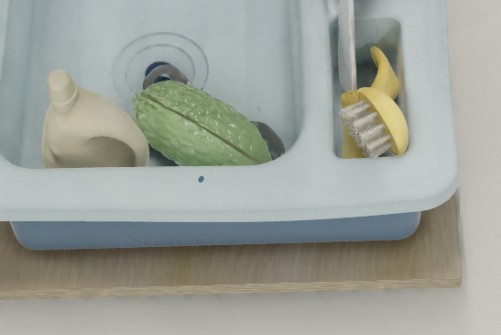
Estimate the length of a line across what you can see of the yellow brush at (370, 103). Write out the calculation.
Physical size ≈ 2.9 cm
Edge pixels: (340, 110), (393, 99)
Size in pixels = sqrt((393 - 340)^2 + (110 - 99)^2) = 54 px
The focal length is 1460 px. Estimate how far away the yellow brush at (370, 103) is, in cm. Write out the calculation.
Depth = focal length * physical size / size in pixels = 1460 * 2.9 / 54 = 78.4 cm
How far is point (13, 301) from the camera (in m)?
0.848
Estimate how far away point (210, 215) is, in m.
0.771
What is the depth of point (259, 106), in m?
0.870
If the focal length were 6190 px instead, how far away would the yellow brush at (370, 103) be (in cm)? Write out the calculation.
Depth = focal length * physical size / size in pixels = 6190 * 2.9 / 54 = 332.4 cm
